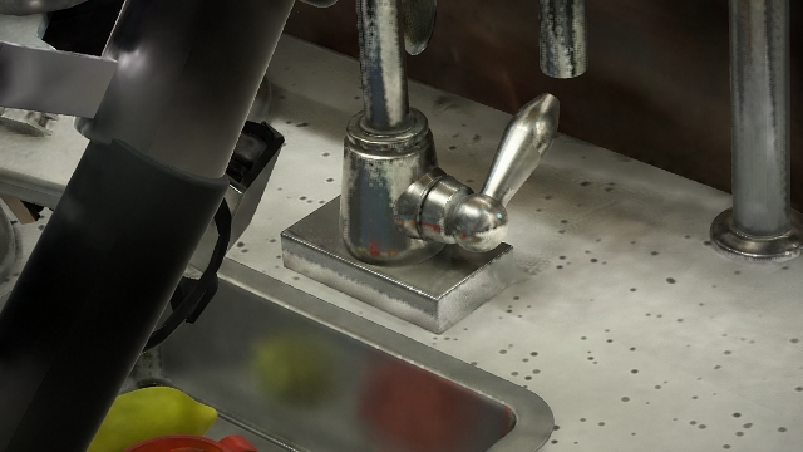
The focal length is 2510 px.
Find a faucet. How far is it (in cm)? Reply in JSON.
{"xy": [383, 87], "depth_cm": 102.7}
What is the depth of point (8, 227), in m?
1.120
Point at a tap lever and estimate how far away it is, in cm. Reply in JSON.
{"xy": [462, 220], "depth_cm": 102.8}
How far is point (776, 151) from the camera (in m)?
1.057
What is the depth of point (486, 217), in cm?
102.7
